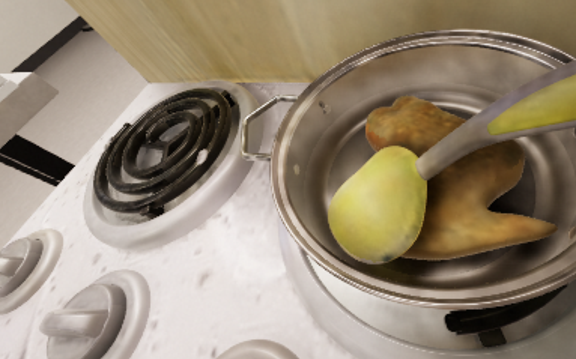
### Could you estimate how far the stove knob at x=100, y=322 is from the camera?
Looking through the camera, the stove knob at x=100, y=322 is about 13.4cm away.

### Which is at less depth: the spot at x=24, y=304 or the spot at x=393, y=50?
Of the spot at x=24, y=304 and the spot at x=393, y=50, the shallower in depth is the spot at x=393, y=50.

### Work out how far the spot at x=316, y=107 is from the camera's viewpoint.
Measured from the camera, the spot at x=316, y=107 is 10.9cm away.

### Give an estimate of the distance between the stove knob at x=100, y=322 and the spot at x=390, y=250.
The distance separating the stove knob at x=100, y=322 and the spot at x=390, y=250 is roughly 13.5cm.

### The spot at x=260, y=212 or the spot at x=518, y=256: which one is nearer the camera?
In the depth comparison of the spot at x=260, y=212 and the spot at x=518, y=256, the closer one is the spot at x=518, y=256.

